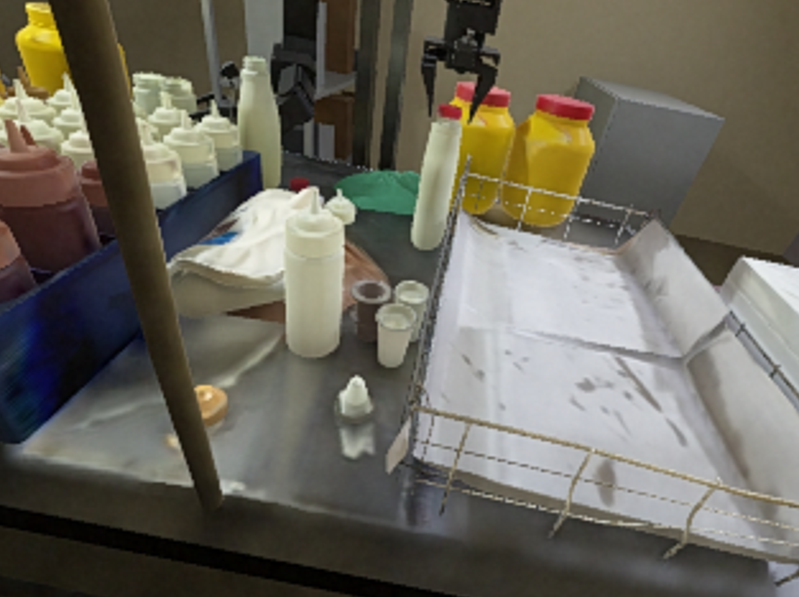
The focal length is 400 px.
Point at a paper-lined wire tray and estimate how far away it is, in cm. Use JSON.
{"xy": [519, 330], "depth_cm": 53.2}
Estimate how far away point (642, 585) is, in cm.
31.6
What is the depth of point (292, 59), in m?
0.973
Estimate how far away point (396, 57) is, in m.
1.196
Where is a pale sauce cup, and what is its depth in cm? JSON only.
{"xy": [394, 348], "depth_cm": 43.8}
